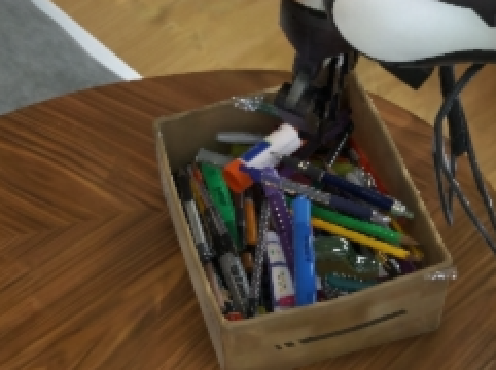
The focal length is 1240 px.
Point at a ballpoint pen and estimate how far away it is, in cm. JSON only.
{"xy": [377, 196], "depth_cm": 108.6}
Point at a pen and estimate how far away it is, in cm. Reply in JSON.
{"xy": [278, 179], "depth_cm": 109.1}
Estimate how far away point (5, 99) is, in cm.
193.8
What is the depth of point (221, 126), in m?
1.165
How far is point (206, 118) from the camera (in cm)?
114.7
